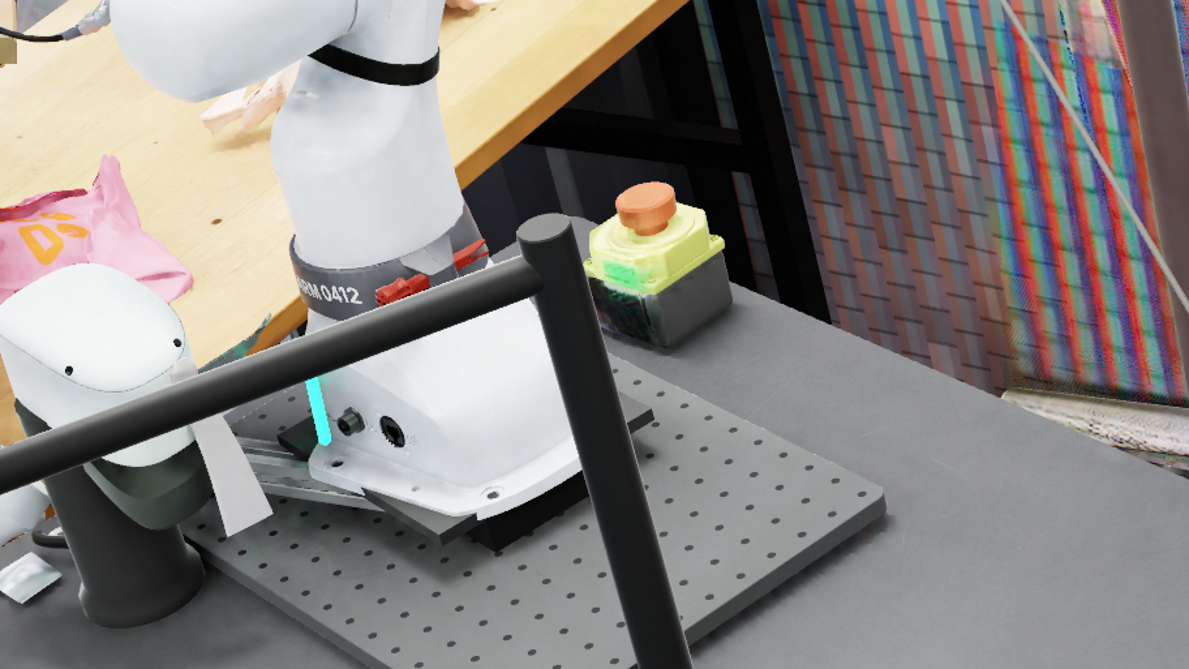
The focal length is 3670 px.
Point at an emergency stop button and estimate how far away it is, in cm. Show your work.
Location: (638, 291)
Opposite edges: (615, 215), (694, 329)
Size in pixels = √((694 − 615)² + (329 − 215)²) = 139 px
Real size ≈ 9.8 cm
Depth = focal length × real size / size in pixels = 3670 × 9.8 / 139 = 258.7 cm
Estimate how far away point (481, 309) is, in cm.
202.6
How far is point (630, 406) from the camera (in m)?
2.38
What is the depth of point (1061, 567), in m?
2.21
